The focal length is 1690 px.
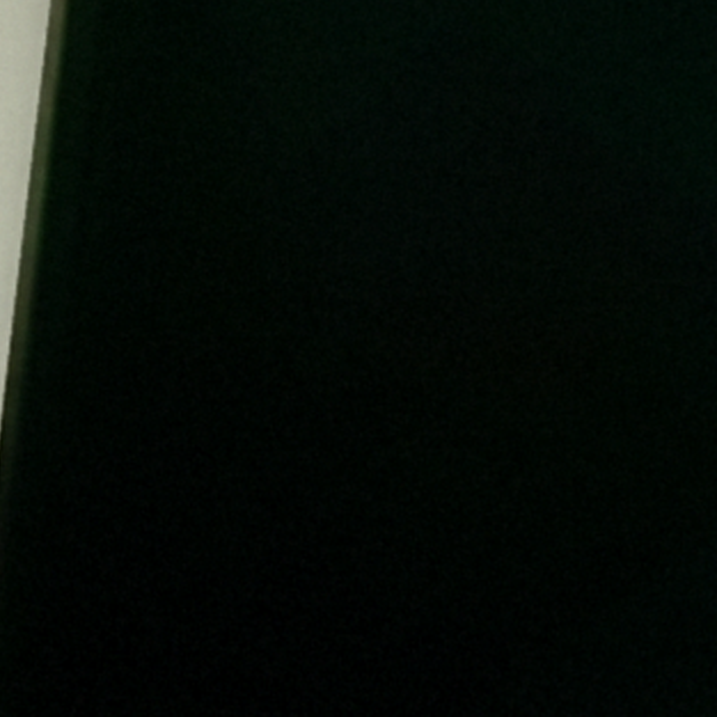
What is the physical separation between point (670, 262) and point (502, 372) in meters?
0.019

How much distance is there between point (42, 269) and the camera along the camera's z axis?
158 mm

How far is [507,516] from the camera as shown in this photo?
142mm

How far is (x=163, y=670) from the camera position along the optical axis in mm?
140

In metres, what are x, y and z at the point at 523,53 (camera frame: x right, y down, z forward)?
(0.016, -0.030, 0.163)

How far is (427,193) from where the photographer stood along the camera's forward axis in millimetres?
157

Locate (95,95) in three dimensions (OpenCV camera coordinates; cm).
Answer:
(-2.6, -2.6, 16.6)

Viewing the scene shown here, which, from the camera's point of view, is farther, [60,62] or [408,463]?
[60,62]

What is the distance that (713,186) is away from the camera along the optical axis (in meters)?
0.154

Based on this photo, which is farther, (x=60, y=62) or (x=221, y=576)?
(x=60, y=62)

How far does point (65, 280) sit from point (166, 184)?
1.3 cm

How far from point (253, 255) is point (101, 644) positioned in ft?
0.124

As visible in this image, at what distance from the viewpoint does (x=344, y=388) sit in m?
0.149

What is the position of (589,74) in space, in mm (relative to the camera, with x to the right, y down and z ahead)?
(22, -28, 161)

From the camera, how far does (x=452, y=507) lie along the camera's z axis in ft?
0.469

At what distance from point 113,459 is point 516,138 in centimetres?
4.8

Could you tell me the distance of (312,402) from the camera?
0.488 feet

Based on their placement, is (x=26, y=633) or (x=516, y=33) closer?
(x=26, y=633)

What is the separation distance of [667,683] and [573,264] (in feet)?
0.128

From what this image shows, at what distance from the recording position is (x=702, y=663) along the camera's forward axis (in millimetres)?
135
